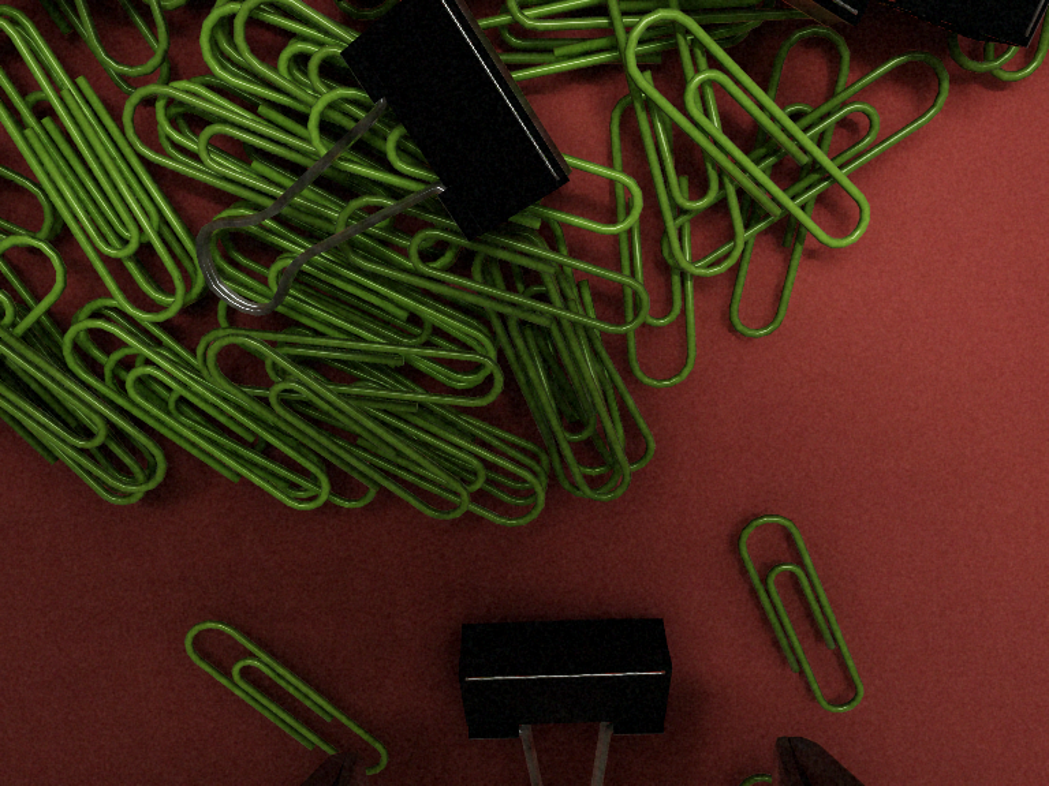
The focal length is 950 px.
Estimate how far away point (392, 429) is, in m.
0.101
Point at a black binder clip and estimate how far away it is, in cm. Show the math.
Pixel: (601, 651)
Edge pixels: (463, 702), (667, 702)
Span in the image = 667 - 463 = 204 px
True span ≈ 2.5 cm
Depth = focal length * true span / span in the image = 950 * 2.5 / 204 = 11.6 cm
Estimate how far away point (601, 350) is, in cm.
9.9
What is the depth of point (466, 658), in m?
0.111
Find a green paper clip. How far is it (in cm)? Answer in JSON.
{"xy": [572, 64], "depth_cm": 8.8}
